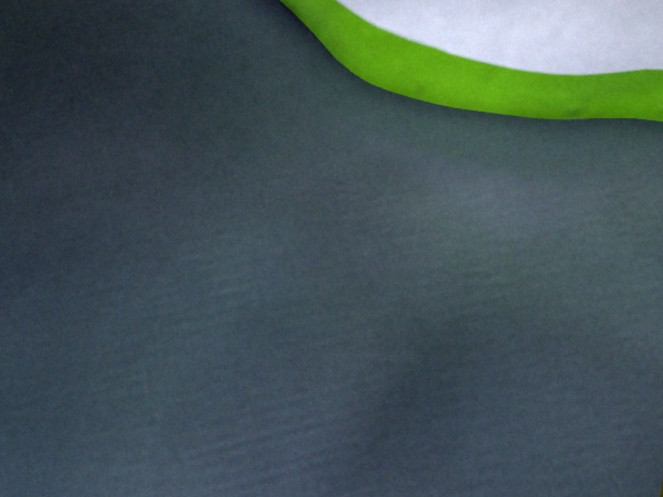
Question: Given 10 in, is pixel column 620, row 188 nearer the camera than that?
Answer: Yes.

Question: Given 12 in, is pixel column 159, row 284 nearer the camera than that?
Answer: Yes.

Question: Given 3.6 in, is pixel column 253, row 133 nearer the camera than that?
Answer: No.

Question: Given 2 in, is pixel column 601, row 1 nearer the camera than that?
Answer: No.

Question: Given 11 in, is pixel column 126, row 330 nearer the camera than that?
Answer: Yes.

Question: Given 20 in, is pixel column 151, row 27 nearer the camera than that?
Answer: Yes.

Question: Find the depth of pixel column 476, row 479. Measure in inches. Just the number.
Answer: 5.4

